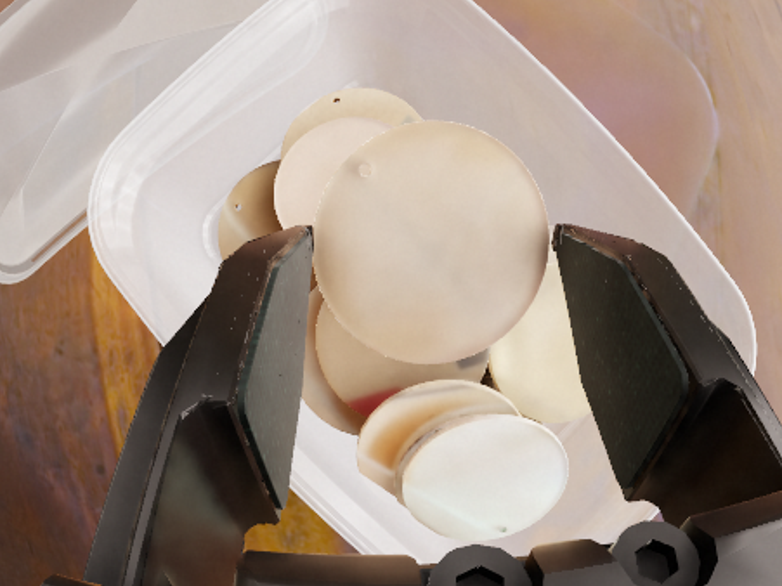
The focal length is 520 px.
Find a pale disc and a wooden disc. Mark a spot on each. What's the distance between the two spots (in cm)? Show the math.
Pale disc: at (453, 486), depth ≈ 13.7 cm
Wooden disc: at (363, 106), depth ≈ 16.9 cm
Difference in the image plane ≈ 11.8 cm
Depth difference = 16.9 − 13.7 = 3.2 cm
Straight-line distance = √(difference in the image plane² + depth difference²) = √(11.8² + 3.2²) = 12.2 cm
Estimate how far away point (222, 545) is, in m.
0.054
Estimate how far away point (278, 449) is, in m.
0.065
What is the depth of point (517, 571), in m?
0.023
